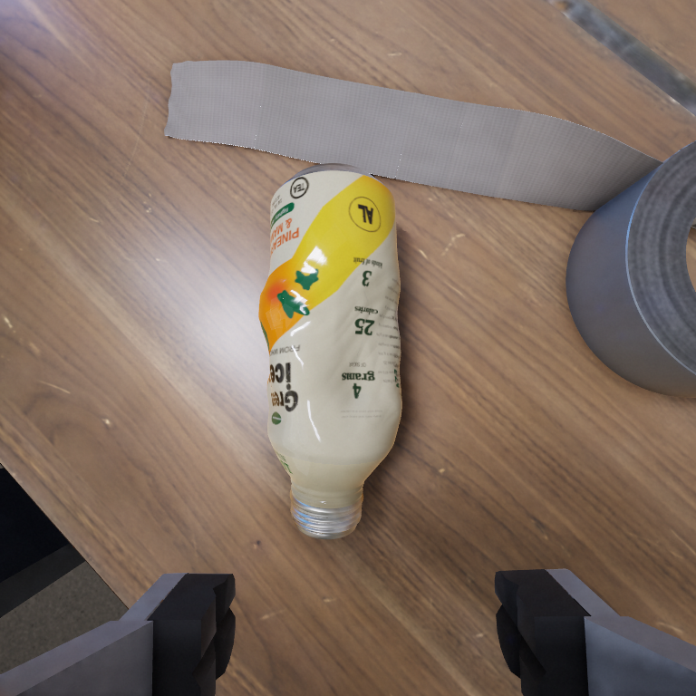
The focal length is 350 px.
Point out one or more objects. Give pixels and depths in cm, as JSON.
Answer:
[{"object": "grey duct tape", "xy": [606, 294], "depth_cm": 18.2}, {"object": "bottle", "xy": [338, 315], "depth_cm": 15.5}]

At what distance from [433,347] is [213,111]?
20.8 cm

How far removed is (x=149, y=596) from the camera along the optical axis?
67 mm

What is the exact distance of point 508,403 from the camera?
0.697 ft

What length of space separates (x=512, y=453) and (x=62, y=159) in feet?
1.13

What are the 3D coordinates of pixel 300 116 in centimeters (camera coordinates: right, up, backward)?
(-3.0, 14.6, -22.3)

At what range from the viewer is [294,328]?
0.15 metres

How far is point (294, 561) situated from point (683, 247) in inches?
10.25

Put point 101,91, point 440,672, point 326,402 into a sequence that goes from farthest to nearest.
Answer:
point 101,91 → point 440,672 → point 326,402

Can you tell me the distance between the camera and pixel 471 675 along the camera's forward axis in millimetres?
200

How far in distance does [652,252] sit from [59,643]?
160.5 centimetres

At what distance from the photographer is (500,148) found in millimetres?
208

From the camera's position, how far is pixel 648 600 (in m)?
0.20

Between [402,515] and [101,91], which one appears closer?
[402,515]

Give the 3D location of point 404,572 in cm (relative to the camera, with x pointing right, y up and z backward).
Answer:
(3.3, -13.1, -20.6)

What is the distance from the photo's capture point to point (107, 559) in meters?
0.21

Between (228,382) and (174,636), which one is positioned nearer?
(174,636)

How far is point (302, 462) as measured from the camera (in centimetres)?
15.6
